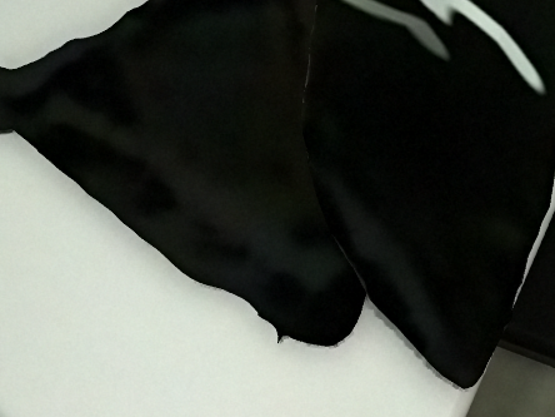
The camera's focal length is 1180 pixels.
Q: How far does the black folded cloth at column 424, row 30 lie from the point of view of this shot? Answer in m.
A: about 0.322 m
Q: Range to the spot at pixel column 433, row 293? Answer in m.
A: about 0.312 m
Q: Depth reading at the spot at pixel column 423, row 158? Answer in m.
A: about 0.314 m
